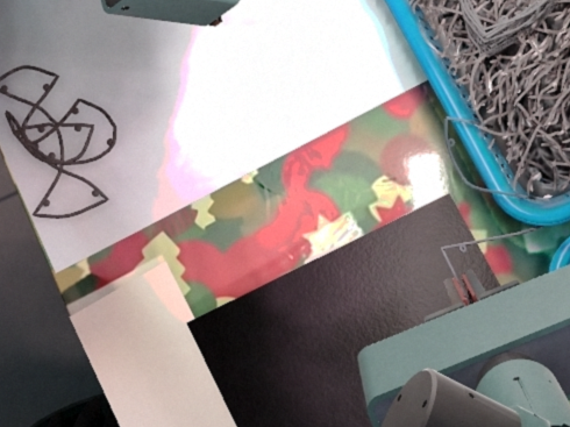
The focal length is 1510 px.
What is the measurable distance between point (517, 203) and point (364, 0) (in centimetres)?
21.7

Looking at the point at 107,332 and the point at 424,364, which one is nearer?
the point at 424,364

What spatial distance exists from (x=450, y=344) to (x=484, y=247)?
0.804 ft

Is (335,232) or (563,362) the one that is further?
(335,232)

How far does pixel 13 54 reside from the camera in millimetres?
1158

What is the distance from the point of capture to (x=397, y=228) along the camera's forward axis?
108.0 cm

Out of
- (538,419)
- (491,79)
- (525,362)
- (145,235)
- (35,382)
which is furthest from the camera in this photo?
(35,382)

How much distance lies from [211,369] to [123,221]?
130mm

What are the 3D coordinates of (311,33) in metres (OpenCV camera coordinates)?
(0.020, -0.135, 1.131)

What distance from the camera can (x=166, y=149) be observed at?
44.15 inches

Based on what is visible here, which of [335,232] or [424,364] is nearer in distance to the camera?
[424,364]

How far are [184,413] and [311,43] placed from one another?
0.290m

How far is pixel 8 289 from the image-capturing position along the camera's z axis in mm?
1892

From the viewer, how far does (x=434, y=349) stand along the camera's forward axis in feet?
2.754

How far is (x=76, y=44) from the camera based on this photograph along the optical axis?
3.784ft

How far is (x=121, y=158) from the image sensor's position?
1.124m

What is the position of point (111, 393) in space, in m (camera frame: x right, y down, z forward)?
(-0.123, 0.128, 1.075)

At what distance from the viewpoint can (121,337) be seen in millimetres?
1085

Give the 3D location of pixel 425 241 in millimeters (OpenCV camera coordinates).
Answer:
(100, 20, 1075)

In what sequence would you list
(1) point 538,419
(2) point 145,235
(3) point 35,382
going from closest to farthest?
(1) point 538,419 < (2) point 145,235 < (3) point 35,382

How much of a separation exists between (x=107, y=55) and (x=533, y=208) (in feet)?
1.152

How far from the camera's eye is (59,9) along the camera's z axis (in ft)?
3.815

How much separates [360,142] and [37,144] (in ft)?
0.789
